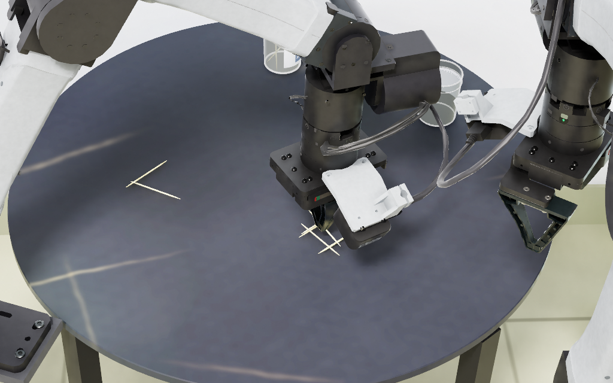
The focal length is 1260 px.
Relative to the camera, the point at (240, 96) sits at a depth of 150 centimeters.
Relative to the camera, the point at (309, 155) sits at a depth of 122 centimeters.
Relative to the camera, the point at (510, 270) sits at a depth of 131 centimeters.
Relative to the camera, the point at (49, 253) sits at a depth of 131 centimeters.
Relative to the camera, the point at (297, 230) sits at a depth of 134 centimeters.
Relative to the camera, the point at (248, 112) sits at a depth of 148 centimeters.
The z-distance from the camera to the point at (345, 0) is 113 centimeters.
